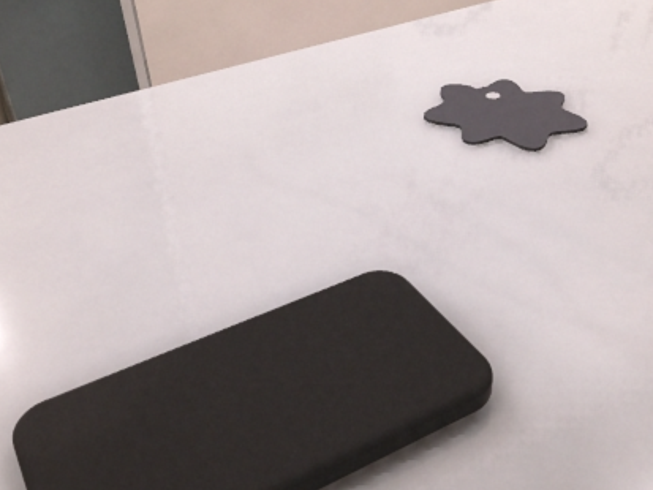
(1) what is distance of the dark grey cutout at pixel (481, 125) to the camera
1: 25.8 cm
2: 45.6 cm
3: 80.6 cm
Solution: 2
(2) Tell me the distance from the camera to pixel (347, 214).
1: 40.2 cm
2: 22.0 cm
Solution: 1
(3) Using depth, how far is pixel (426, 410) from the black slab at pixel (158, 452)?
1: 17.3 cm
2: 4.7 cm
3: 33.2 cm
4: 9.0 cm
Solution: 4
(4) Are the camera and pixel (547, 437) less than 17 cm apart?
1: Yes
2: No
Solution: 2
(5) In this picture, how far from the camera is the black slab at pixel (158, 452)?
1: 11.0 cm
2: 17.5 cm
3: 44.1 cm
4: 27.8 cm
Solution: 4
(6) From this vantage point, how far off is pixel (426, 410)?
1: 28.4 cm
2: 16.2 cm
Solution: 1
(7) What's the distance to pixel (179, 256) from the camera position?
1: 38.3 cm
2: 178.5 cm
3: 64.0 cm
4: 106.9 cm
Solution: 1
